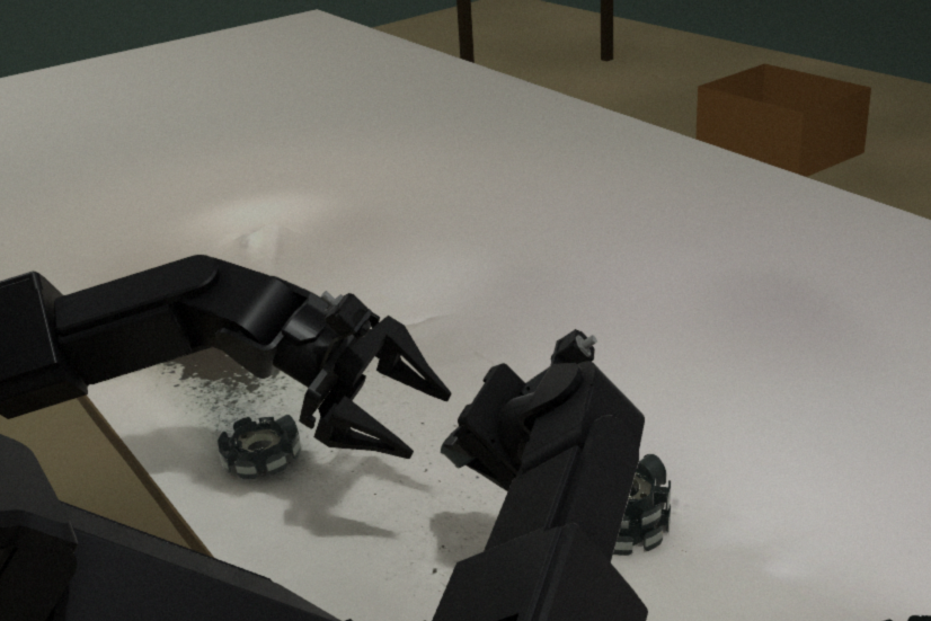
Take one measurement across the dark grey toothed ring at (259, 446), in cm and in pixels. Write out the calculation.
Actual size ≈ 8.9 cm
Edge pixels: (217, 449), (300, 445)
Size in the image = √((300 - 217)² + (449 - 445)²) = 83 px
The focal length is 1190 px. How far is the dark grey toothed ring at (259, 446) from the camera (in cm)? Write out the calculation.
Distance = focal length · actual size / size in the image = 1190 · 8.9 / 83 = 127.6 cm
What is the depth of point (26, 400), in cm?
105.8
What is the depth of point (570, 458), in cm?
79.3
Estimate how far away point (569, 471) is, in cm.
78.3
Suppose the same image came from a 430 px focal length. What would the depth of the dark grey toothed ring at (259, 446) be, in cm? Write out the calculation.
Distance = focal length · actual size / size in the image = 430 · 8.9 / 83 = 46.1 cm
